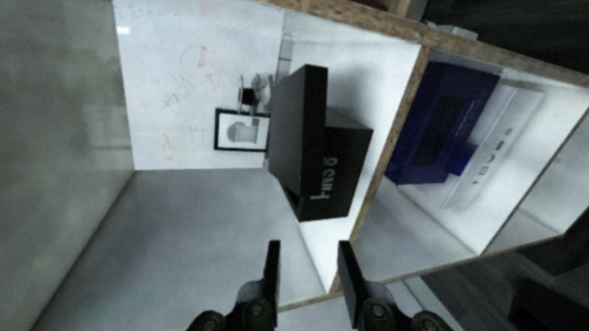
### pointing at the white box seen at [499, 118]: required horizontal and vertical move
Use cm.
Correction is 27.3 cm right and 5.4 cm up.

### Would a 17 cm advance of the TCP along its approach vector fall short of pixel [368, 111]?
No

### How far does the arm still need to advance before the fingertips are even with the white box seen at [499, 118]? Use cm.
About 17.3 cm along the axis.

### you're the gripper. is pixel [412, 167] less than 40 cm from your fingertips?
Yes

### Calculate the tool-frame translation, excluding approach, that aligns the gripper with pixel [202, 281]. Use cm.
Go 11.7 cm left and 12.3 cm down.

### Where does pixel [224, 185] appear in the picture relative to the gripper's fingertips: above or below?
Pixel [224, 185] appears above the gripper's fingertips in the picture.

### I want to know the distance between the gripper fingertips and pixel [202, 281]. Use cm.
I estimate 18.8 cm.

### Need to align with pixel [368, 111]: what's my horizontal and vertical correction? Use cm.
6.2 cm right and 7.7 cm up, roughly.

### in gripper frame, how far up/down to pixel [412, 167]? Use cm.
Shift 2.0 cm down.

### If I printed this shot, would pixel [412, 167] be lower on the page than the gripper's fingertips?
No.

